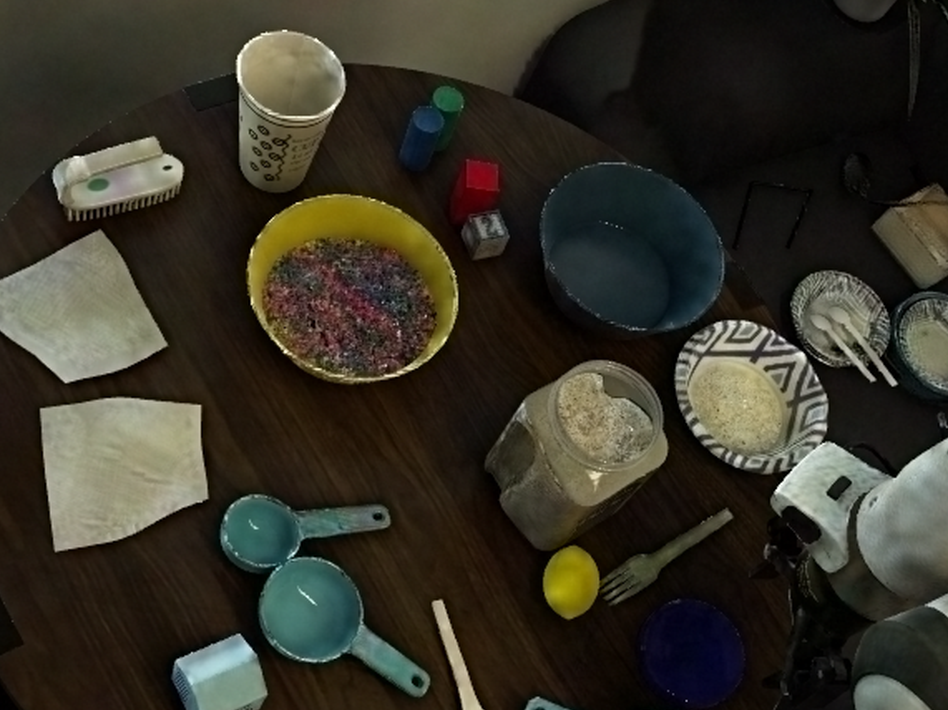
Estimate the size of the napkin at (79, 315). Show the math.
Real span ≈ 10.5 cm
Edges: (21, 345), (136, 286)
Span in the image = √((136 - 21)² + (345 - 286)²) = 129 px
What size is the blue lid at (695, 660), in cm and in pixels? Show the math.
Real span ≈ 9.3 cm
Edges: (649, 614), (729, 694)
Span in the image = √((729 - 649)² + (694 - 614)²) = 113 px
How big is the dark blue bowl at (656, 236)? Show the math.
Real span ≈ 16.0 cm
Edges: (611, 162), (650, 334)
Span in the image = √((650 - 611)² + (334 - 162)²) = 176 px
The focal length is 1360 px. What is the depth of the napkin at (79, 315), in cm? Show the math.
Distance from the camera = focal length · real span / span in the image = 1360 · 10.5 / 129 = 110.7 cm
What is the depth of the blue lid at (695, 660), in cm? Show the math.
Distance from the camera = focal length · real span / span in the image = 1360 · 9.3 / 113 = 111.9 cm
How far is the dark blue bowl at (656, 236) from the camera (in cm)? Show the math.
Distance from the camera = focal length · real span / span in the image = 1360 · 16.0 / 176 = 123.6 cm
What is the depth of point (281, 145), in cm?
113.4
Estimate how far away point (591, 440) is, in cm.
107.5
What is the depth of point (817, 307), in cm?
216.0
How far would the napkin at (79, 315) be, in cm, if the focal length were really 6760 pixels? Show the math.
Distance from the camera = focal length · real span / span in the image = 6760 · 10.5 / 129 = 550.2 cm
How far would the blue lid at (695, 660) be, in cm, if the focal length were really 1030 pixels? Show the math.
Distance from the camera = focal length · real span / span in the image = 1030 · 9.3 / 113 = 84.8 cm
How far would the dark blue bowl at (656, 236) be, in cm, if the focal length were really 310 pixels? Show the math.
Distance from the camera = focal length · real span / span in the image = 310 · 16.0 / 176 = 28.2 cm
